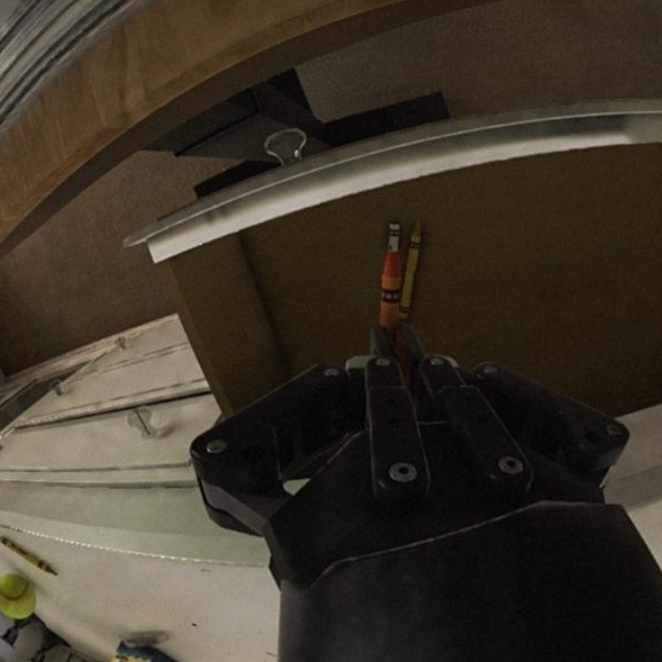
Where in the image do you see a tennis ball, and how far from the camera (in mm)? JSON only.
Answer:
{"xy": [10, 596], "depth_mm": 270}

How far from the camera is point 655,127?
0.149 metres

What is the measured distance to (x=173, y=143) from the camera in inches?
12.19

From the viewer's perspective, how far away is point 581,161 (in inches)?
10.65

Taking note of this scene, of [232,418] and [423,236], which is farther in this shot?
[423,236]

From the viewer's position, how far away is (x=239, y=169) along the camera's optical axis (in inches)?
32.93

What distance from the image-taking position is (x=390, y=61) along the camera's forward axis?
2.525 feet

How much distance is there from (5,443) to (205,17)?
2.534 ft

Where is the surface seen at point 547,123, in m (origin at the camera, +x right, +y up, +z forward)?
(0.118, 0.116, 0.166)

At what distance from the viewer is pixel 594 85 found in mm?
686

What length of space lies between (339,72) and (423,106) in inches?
9.63

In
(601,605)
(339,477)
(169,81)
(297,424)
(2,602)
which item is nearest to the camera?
(601,605)

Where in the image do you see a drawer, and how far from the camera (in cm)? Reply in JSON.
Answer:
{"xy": [133, 393], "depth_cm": 52.3}

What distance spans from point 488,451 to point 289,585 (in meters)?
0.052

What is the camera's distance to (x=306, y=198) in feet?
0.677

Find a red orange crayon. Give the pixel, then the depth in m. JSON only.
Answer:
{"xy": [392, 260], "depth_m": 0.155}

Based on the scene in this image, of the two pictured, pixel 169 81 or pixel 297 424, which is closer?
pixel 297 424

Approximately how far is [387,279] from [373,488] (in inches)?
3.90

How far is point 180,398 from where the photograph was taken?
49.4 cm

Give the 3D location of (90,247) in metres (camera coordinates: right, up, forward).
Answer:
(-0.795, 0.283, 1.080)
